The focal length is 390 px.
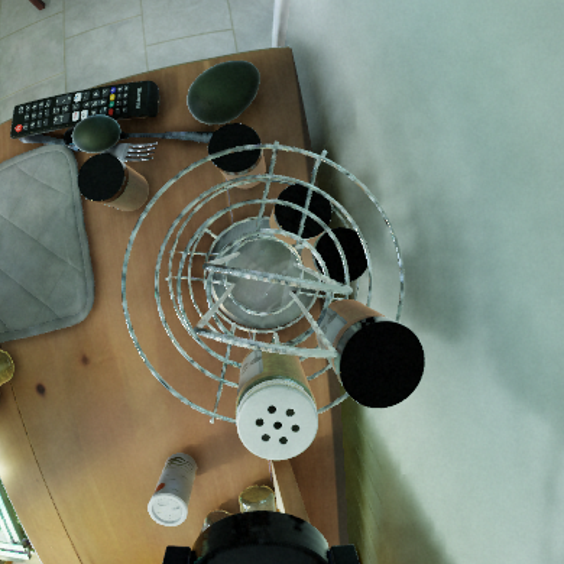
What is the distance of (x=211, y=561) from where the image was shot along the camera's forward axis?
0.081 m

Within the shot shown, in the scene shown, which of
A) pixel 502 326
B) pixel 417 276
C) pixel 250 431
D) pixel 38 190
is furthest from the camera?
pixel 38 190

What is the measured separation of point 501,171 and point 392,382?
11.0cm

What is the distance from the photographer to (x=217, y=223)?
1.338ft

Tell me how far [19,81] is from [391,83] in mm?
1584

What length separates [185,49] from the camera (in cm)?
122.1

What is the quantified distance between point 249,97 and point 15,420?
470 mm

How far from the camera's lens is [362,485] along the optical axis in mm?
485

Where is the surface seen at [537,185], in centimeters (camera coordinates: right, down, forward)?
(9.2, -4.0, 12.2)

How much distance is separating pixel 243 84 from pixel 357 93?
11.1 cm

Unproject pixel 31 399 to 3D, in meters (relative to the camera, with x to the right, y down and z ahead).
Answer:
(-0.312, 0.132, 0.401)

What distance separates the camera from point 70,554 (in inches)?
16.36

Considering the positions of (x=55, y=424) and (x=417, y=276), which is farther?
(x=55, y=424)

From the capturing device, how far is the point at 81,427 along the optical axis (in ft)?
1.339

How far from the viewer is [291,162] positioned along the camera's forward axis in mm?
405

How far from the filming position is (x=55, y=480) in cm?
40.9

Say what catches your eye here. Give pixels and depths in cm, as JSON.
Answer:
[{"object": "wire rack", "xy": [249, 275], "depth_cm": 14.8}, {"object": "grey quilted mat", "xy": [18, 240], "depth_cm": 38.3}, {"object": "avocado", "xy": [219, 87], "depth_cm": 34.1}, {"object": "white bottle", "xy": [165, 503], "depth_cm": 33.2}]

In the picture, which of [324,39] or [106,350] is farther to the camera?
[106,350]
